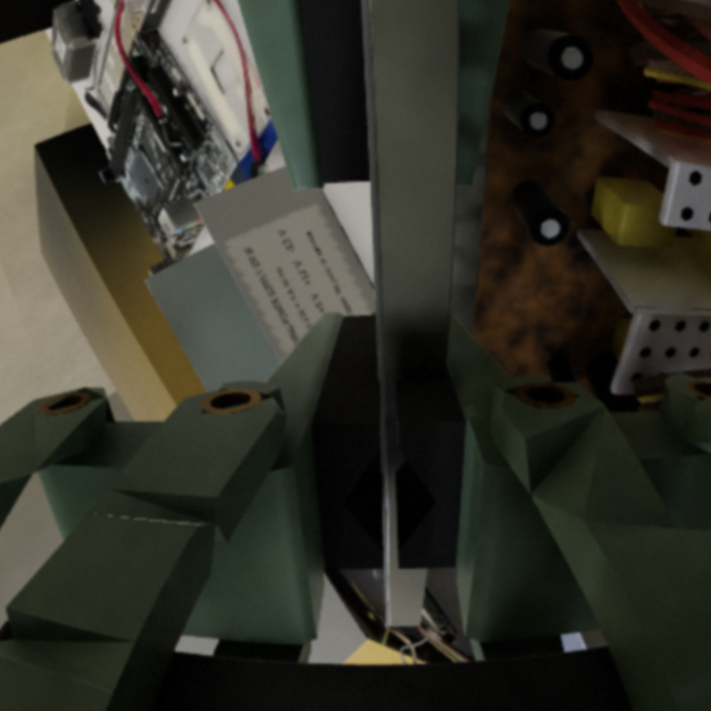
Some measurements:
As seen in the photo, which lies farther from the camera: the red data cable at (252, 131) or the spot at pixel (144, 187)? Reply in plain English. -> Of the pair the red data cable at (252, 131) and the spot at pixel (144, 187), the one farther out is the spot at pixel (144, 187).
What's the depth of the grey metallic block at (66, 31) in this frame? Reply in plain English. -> Seen from the camera, the grey metallic block at (66, 31) lies at a depth of 40.1 centimetres.
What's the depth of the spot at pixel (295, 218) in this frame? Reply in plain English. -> The camera is separated from the spot at pixel (295, 218) by 29.4 centimetres.
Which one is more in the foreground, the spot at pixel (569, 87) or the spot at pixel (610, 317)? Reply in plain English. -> Between the spot at pixel (569, 87) and the spot at pixel (610, 317), the one that comes first in depth is the spot at pixel (569, 87).
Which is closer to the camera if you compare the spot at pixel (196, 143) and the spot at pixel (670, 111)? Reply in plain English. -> Of the spot at pixel (196, 143) and the spot at pixel (670, 111), nearest the camera position is the spot at pixel (670, 111).
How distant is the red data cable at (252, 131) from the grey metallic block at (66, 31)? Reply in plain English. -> The grey metallic block at (66, 31) and the red data cable at (252, 131) sit about 32.3 centimetres from each other.
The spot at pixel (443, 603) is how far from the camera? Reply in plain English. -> The camera sees the spot at pixel (443, 603) at a depth of 39.9 centimetres.
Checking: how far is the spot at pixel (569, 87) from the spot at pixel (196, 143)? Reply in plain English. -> Measured in 3D, the distance from the spot at pixel (569, 87) to the spot at pixel (196, 143) is 31.7 centimetres.
